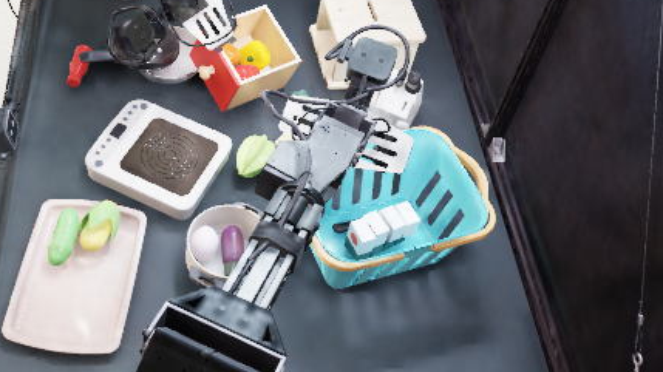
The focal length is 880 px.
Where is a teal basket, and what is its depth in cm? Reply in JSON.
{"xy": [331, 263], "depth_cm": 106.9}
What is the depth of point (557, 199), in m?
1.180
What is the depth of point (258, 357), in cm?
65.1
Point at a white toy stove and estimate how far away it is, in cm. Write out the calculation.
Pixel: (159, 139)
Edge pixels: (103, 131), (211, 182)
Size in pixels = √((211 - 103)² + (182 - 131)²) = 119 px
Real size ≈ 18.0 cm
Distance from the camera = focal length · real size / size in pixels = 880 · 18.0 / 119 = 133.1 cm
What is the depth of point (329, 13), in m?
1.415
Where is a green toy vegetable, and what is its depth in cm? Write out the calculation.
Pixel: (62, 232)
Edge pixels: (54, 265), (74, 210)
Size in pixels = √((74 - 54)² + (265 - 210)²) = 59 px
Real size ≈ 8.1 cm
Distance from the camera = focal length · real size / size in pixels = 880 · 8.1 / 59 = 120.8 cm
